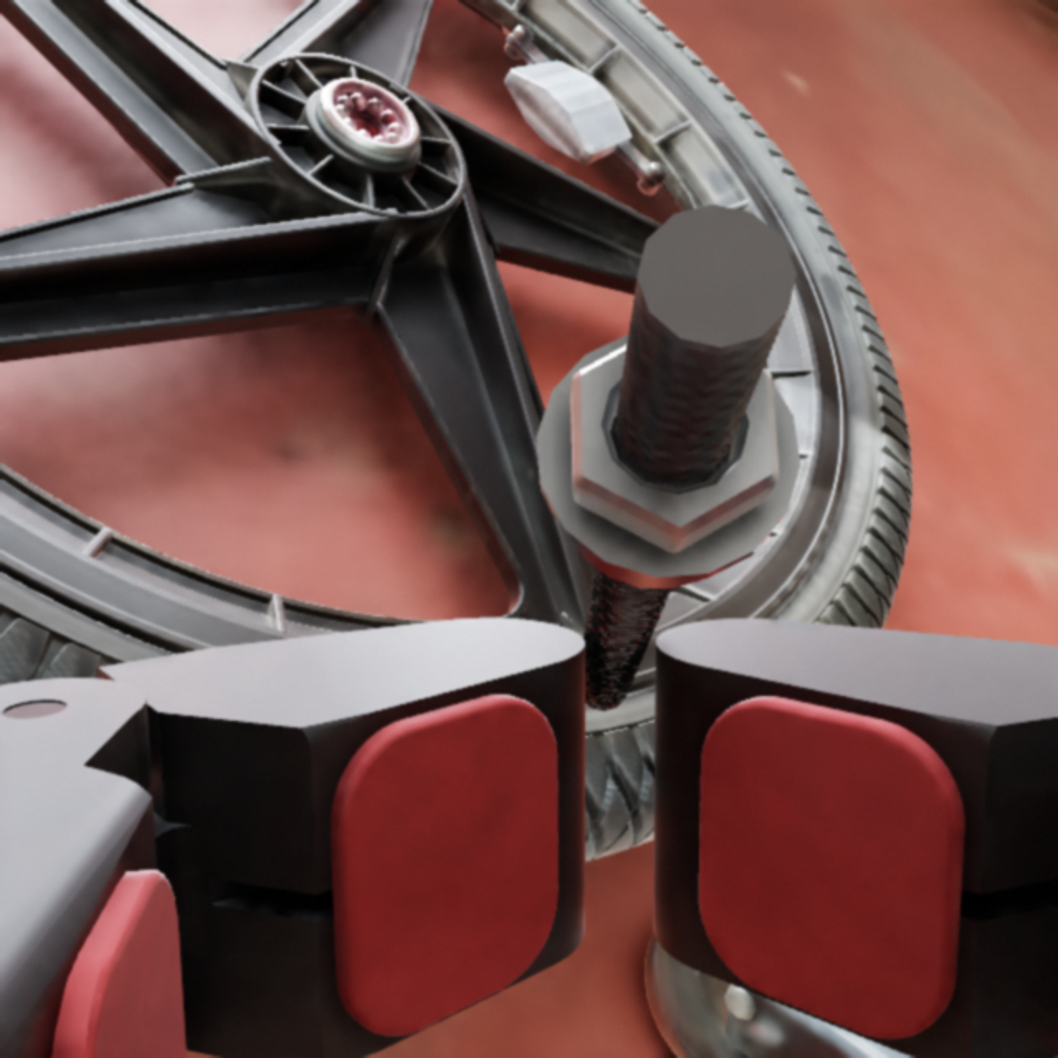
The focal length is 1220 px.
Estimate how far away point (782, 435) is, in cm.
9.2
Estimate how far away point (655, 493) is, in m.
0.09
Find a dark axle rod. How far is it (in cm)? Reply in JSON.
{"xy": [648, 407], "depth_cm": 7.6}
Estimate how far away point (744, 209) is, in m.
0.54
